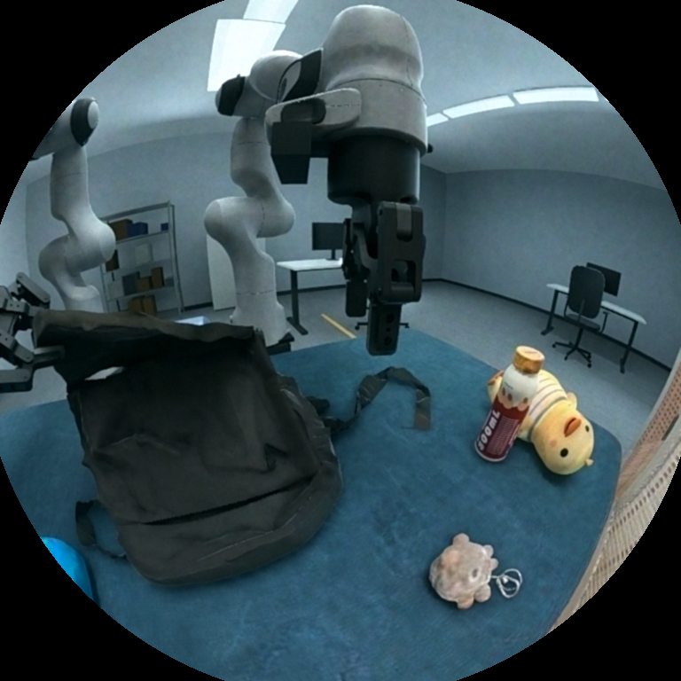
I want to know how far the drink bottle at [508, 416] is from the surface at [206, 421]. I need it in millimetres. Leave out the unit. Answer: 368
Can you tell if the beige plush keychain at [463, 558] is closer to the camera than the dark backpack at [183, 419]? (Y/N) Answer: Y.
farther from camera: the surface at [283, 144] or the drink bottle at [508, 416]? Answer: drink bottle at [508, 416]
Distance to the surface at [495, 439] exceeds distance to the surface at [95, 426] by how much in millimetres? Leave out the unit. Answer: 101
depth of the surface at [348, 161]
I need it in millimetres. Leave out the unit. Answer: 141
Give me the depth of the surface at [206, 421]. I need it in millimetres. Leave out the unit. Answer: 249
